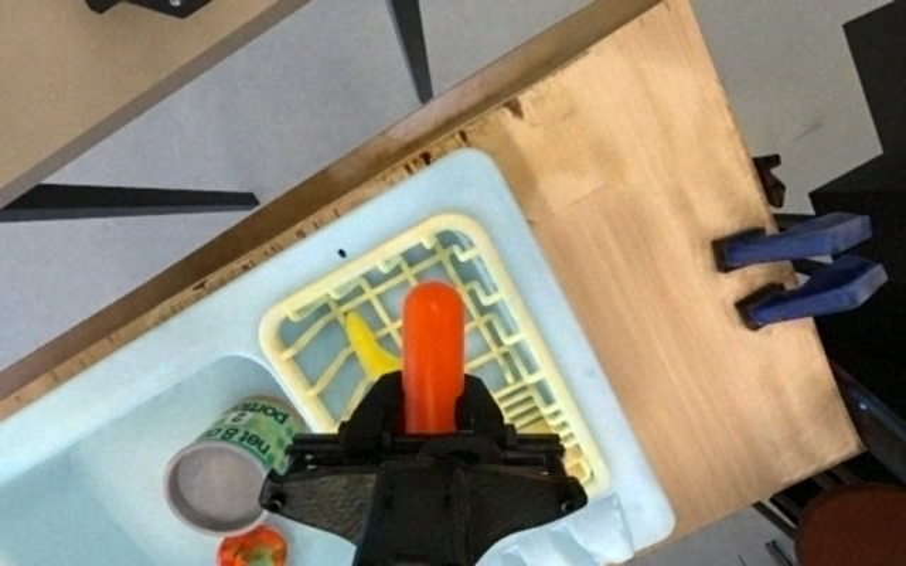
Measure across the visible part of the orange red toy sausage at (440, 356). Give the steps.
Actual size ≈ 2.5 cm
Opposite edges: (402, 356), (464, 356)
Size in the image = 464 - 402 = 62 px
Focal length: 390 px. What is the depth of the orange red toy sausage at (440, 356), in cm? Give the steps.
Distance from the camera = focal length × actual size / size in the image = 390 × 2.5 / 62 = 15.7 cm
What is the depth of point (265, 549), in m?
0.27
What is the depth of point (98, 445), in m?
0.28
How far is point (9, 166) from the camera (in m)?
0.29
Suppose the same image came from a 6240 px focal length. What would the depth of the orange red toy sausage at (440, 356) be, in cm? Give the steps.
Distance from the camera = focal length × actual size / size in the image = 6240 × 2.5 / 62 = 251.6 cm
